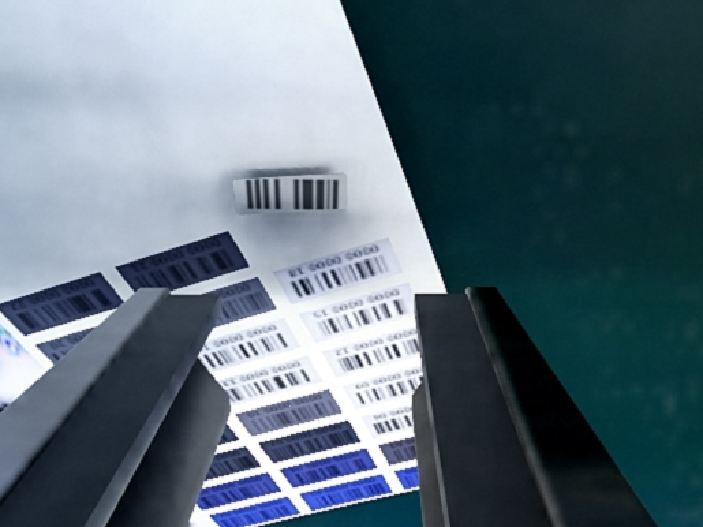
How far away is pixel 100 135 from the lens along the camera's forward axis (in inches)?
4.08

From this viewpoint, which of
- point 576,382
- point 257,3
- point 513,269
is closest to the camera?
point 257,3

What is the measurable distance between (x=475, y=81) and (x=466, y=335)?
0.04 metres

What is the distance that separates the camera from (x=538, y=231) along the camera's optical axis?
0.12 metres

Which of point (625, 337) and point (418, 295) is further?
point (625, 337)

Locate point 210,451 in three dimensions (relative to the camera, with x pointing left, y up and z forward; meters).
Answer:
(0.019, -0.025, 0.089)

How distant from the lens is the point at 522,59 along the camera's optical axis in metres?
0.10

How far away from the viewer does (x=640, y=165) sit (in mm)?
109

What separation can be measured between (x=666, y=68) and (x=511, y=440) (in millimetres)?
68

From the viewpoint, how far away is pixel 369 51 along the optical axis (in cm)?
9.7

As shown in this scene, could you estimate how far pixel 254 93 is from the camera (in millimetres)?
100

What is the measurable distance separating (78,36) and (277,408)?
0.08 meters

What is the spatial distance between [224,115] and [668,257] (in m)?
0.08

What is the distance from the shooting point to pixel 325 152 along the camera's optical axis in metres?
0.11

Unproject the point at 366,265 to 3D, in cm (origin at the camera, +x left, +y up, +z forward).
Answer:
(-0.3, 0.0, 12.1)

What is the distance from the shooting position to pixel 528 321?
0.431 feet

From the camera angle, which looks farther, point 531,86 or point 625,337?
point 625,337

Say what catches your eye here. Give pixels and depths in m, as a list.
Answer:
- small barcode label sticker [254,197]: 0.107 m
